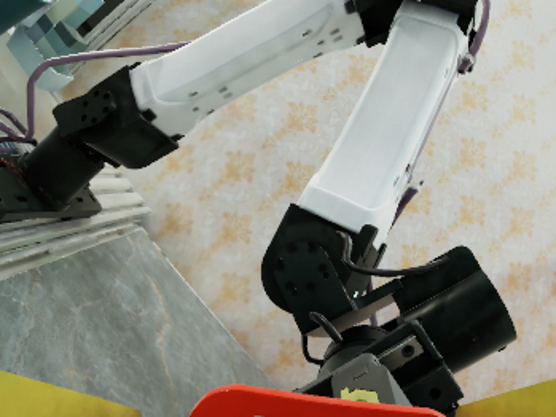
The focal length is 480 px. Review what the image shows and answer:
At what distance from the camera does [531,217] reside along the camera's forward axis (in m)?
0.725

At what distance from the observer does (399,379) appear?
214 millimetres

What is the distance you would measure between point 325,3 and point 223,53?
3.57 inches

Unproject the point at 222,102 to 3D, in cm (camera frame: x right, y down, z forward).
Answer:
(-4.8, -9.1, 40.9)

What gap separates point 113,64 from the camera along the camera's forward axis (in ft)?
2.486

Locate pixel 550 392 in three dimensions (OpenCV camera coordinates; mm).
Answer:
(30, 20, 45)

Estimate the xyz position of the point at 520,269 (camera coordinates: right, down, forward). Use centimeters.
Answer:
(40.1, 10.1, 73.0)

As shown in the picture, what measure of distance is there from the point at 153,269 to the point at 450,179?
1.525 feet

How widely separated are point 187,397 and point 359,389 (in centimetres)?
30.5

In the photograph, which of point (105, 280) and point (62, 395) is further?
point (105, 280)

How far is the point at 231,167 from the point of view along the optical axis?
74.6cm

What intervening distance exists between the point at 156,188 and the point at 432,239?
0.445 meters

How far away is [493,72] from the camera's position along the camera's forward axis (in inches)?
28.41

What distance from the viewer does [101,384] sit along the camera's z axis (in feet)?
1.120

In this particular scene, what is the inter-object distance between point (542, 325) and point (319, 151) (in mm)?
488

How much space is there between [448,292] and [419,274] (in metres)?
0.022

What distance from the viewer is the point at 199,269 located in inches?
30.04

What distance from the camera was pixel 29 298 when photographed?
338 mm

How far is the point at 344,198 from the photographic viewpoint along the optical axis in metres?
0.304
